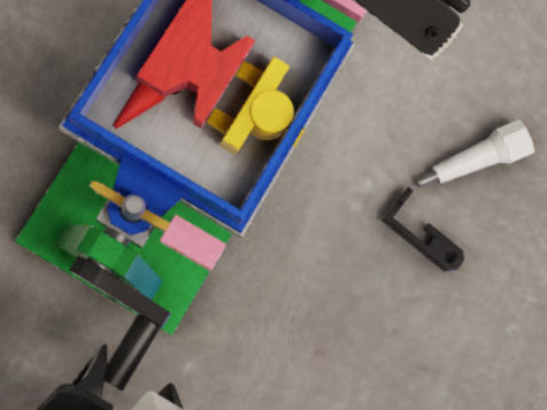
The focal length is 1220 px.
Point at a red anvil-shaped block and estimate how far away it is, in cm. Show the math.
Position in the image: (156, 80)
Edge pixels: (154, 48), (224, 92)
Apparent size = √((224 − 154)² + (92 − 48)²) = 83 px
Actual size ≈ 4.3 cm
Distance = focal length × actual size ÷ apparent size = 1220 × 4.3 ÷ 83 = 63.2 cm
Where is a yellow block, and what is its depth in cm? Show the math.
Position in the image: (260, 110)
Edge pixels: (229, 152), (285, 63)
Apparent size = √((285 − 229)² + (152 − 63)²) = 105 px
Actual size ≈ 5.5 cm
Distance = focal length × actual size ÷ apparent size = 1220 × 5.5 ÷ 105 = 63.9 cm
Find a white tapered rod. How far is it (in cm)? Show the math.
Position in the image: (506, 144)
Edge pixels: (416, 184), (529, 134)
Apparent size = √((529 − 416)² + (184 − 134)²) = 124 px
Actual size ≈ 7.4 cm
Distance = focal length × actual size ÷ apparent size = 1220 × 7.4 ÷ 124 = 72.8 cm
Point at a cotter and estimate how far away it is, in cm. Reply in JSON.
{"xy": [189, 241], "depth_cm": 61.3}
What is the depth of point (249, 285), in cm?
71.6
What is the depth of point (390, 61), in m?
0.757
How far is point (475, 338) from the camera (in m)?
0.726
